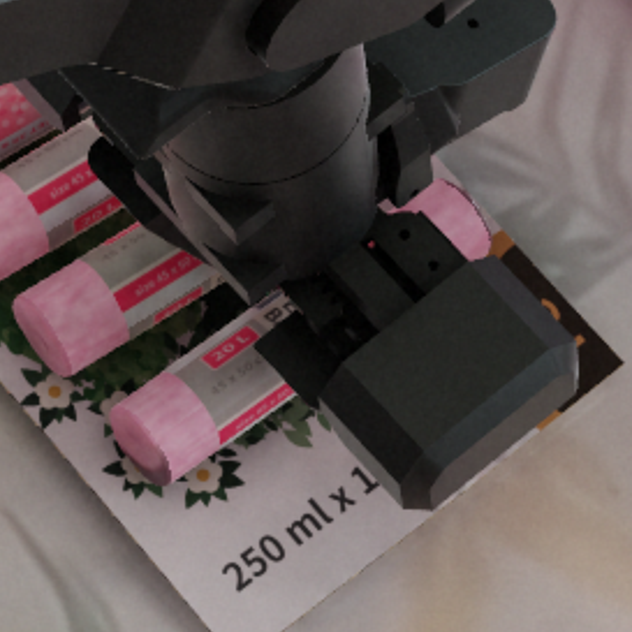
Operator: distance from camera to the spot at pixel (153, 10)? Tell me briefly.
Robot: Maybe 4.2 ft.
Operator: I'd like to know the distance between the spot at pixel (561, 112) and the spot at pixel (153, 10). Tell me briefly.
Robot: About 1.2 ft apart.
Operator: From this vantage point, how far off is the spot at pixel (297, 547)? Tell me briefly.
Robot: I'd estimate 5.1 ft.
